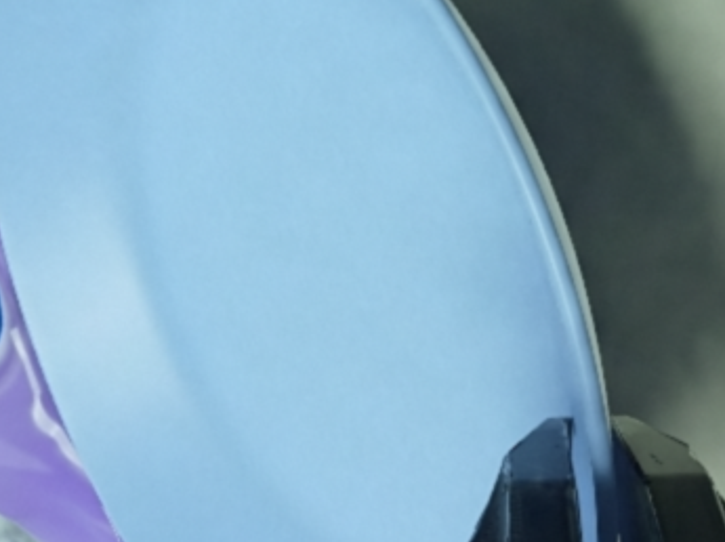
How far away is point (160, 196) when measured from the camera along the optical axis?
220 millimetres

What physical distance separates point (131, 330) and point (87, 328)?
0.037ft

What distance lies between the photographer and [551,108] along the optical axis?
0.174 metres

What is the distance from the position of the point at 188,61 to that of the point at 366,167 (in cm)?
5.9

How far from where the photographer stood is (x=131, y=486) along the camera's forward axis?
0.787 ft

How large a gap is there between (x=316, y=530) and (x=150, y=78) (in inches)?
4.34

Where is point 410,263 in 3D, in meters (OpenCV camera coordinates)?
(0.009, -0.002, 0.153)

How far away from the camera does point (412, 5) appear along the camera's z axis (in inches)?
5.00

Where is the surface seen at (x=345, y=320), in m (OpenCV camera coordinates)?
(-0.003, 0.009, 0.175)

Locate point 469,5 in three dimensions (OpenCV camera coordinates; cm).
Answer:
(2.3, -5.8, 18.2)

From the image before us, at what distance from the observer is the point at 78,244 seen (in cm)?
23.8

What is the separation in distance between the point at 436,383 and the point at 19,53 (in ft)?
0.417

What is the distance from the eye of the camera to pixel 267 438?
0.217 m

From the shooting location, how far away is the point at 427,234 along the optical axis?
0.480 ft

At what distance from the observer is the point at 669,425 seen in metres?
0.180

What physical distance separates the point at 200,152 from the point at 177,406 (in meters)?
0.074

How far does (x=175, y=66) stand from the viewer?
0.636 ft

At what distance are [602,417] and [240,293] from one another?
122mm
